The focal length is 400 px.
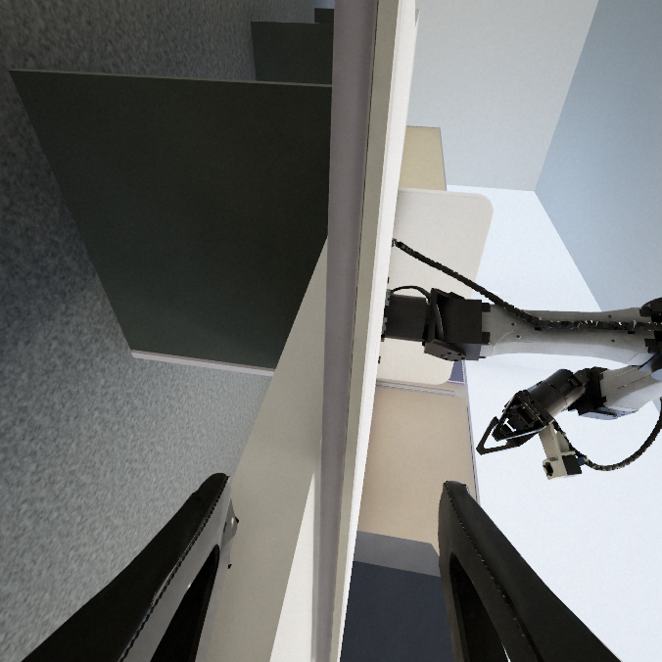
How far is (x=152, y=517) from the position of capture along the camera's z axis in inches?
60.15

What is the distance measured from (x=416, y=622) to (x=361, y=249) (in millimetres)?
380

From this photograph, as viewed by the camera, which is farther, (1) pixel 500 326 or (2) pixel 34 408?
(2) pixel 34 408

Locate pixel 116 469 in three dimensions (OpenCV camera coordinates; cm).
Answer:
(-66.3, 42.6, 127.1)

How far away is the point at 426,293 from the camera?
556 mm

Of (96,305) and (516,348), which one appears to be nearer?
(516,348)

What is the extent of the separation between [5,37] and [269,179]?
0.548 meters

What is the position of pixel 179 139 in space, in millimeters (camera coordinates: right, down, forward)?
(-300, -382, 798)

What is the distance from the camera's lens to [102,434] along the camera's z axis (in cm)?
118.5

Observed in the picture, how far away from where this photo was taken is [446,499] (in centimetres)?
9.1

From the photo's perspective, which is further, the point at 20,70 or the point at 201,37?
the point at 201,37

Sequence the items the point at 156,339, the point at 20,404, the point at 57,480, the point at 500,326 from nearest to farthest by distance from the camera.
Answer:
1. the point at 500,326
2. the point at 20,404
3. the point at 57,480
4. the point at 156,339

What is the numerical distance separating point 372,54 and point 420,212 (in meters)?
0.770

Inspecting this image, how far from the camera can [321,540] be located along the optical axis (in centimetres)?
16.0

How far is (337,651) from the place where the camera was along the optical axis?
0.205 metres

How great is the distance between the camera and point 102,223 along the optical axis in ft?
3.172

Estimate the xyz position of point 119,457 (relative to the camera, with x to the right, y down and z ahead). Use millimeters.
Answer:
(-657, 393, 1283)

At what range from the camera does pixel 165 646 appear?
0.079m

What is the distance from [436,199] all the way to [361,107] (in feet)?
2.485

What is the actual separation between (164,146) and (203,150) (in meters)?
0.083

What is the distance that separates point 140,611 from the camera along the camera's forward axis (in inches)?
2.29

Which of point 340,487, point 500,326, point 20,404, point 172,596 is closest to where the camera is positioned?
point 172,596

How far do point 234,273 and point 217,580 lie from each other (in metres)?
0.952
